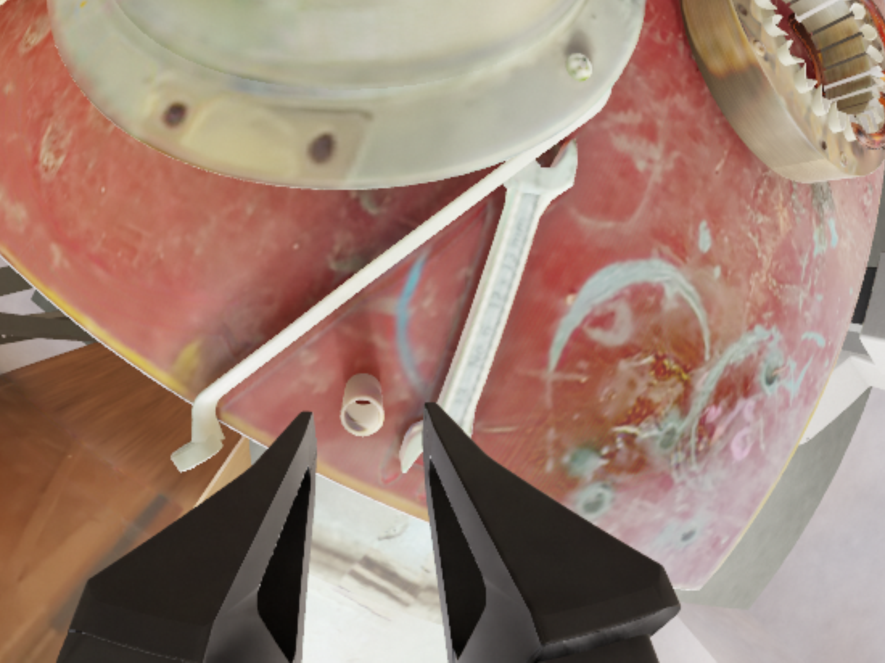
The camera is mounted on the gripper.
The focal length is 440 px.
Planning a pinch grasp on the small hollow cylinder at (354, 417): how wide is it?
=> 0.012 m
Checking: how far is the small hollow cylinder at (354, 417) from my camera right now?
=> 0.140 m
